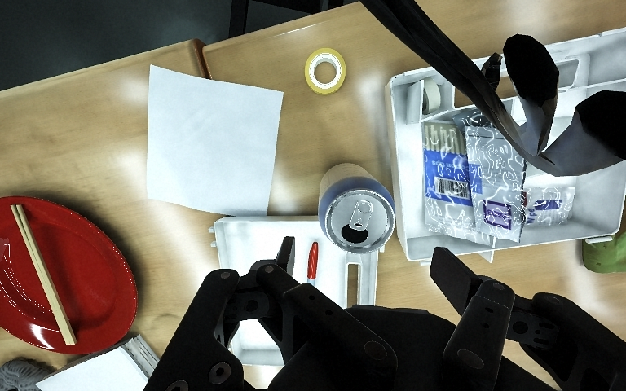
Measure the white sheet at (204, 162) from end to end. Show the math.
Actual size: about 16.5 cm
Edges: (197, 209), (217, 80)
Apparent size = sqrt((217 - 197)^2 + (209 - 80)^2) = 131 px
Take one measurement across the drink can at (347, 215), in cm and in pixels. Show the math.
Actual size: about 6.1 cm
Edges: (326, 237), (380, 183)
Apparent size = sqrt((380 - 326)^2 + (237 - 183)^2) = 76 px
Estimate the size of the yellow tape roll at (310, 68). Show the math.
Actual size: about 4.4 cm
Edges: (304, 71), (345, 71)
Apparent size = 345 - 304 = 41 px
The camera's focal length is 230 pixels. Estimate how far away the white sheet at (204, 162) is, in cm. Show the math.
Depth = focal length * actual size / apparent size = 230 * 16.5 / 131 = 29.0 cm
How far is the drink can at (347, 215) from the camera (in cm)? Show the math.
Depth = focal length * actual size / apparent size = 230 * 6.1 / 76 = 18.5 cm
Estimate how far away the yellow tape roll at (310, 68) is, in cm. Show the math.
Depth = focal length * actual size / apparent size = 230 * 4.4 / 41 = 24.7 cm
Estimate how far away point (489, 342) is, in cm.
6.8
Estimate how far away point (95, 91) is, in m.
0.277
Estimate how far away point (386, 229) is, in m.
0.182
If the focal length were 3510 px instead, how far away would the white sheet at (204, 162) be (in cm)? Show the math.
Depth = focal length * actual size / apparent size = 3510 * 16.5 / 131 = 442.1 cm
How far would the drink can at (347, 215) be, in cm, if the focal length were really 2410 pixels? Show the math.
Depth = focal length * actual size / apparent size = 2410 * 6.1 / 76 = 193.4 cm
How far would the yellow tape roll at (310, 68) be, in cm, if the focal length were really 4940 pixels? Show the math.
Depth = focal length * actual size / apparent size = 4940 * 4.4 / 41 = 530.1 cm
